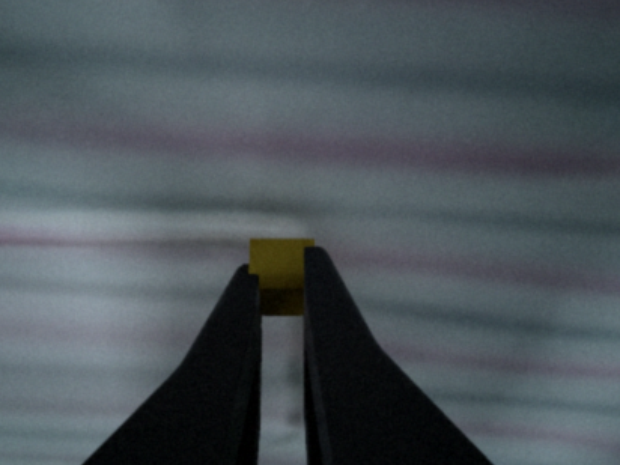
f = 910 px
which nearer the spot at pixel [315, 435] or the spot at pixel [315, 358]:
the spot at pixel [315, 358]
nearer item, the spot at pixel [334, 310] vs the spot at pixel [118, 434]:
the spot at pixel [118, 434]
nearer item, the spot at pixel [303, 253] vs the spot at pixel [367, 387]:
the spot at pixel [367, 387]
the spot at pixel [235, 419] depth:
0.103 m
